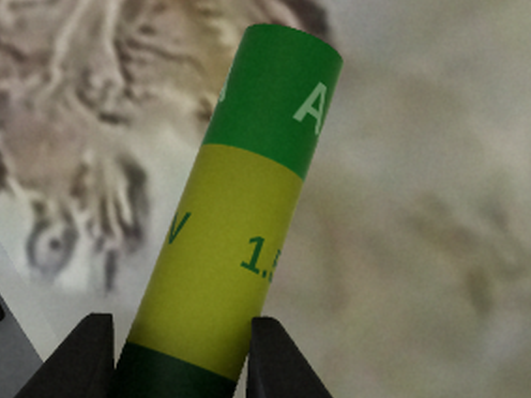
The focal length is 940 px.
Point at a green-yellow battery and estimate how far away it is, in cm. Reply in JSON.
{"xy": [205, 314], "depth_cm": 10.5}
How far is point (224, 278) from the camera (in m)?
0.106
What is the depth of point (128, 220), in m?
0.208
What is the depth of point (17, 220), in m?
0.208
